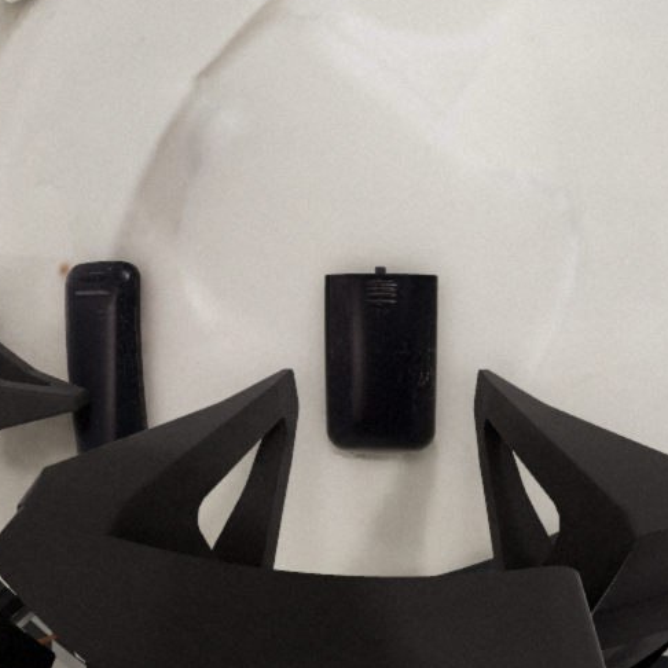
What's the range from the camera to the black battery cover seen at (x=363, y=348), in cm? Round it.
13 cm
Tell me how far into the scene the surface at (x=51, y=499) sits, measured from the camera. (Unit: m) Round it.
0.04 m
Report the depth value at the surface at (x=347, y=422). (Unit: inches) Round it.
5 in
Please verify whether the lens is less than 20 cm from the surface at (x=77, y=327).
Yes
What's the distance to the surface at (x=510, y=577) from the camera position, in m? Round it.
0.03 m
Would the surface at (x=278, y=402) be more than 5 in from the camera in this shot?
No
